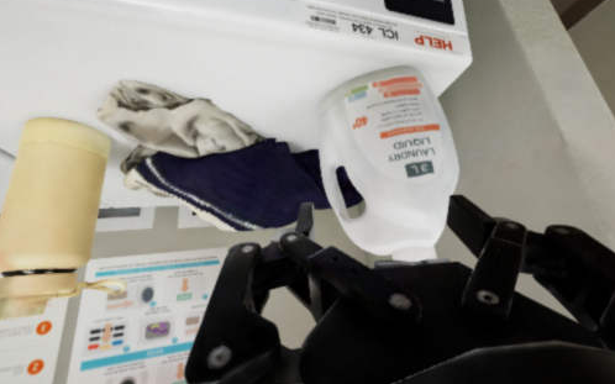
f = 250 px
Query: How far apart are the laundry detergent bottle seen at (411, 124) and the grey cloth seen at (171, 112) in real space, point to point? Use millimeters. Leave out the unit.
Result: 316
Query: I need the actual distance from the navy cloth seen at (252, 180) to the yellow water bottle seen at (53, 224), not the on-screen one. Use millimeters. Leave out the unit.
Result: 252
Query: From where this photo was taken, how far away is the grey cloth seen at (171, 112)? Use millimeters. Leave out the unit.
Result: 358
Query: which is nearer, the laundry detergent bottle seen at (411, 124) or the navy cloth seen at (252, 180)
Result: laundry detergent bottle
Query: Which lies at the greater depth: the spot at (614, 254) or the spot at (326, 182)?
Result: spot at (326, 182)
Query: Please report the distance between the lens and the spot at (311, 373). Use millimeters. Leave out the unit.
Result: 65
